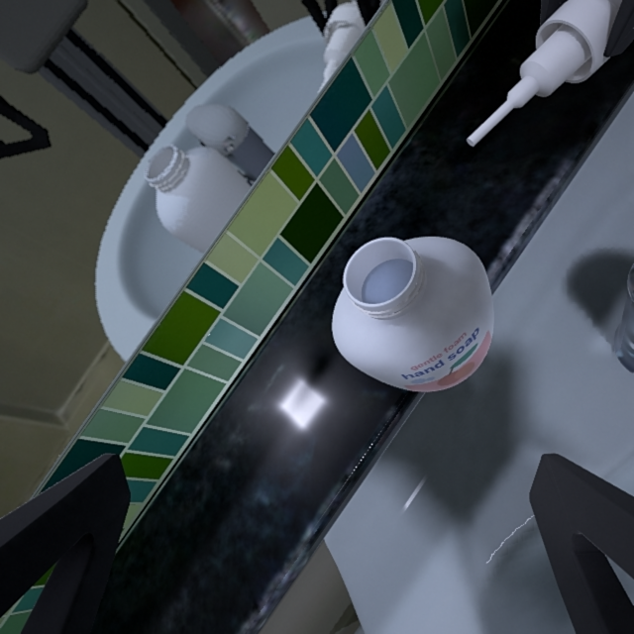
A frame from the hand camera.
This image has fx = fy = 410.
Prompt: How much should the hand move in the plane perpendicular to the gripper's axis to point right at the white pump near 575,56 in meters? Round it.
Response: right by 0.15 and up by 0.10

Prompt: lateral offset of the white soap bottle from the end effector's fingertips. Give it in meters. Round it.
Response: right by 0.05

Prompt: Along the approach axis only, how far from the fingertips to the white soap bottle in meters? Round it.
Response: 0.10

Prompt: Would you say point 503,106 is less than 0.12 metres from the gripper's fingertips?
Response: no

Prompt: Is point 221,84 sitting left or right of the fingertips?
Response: left

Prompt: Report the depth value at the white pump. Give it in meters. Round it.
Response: 0.24

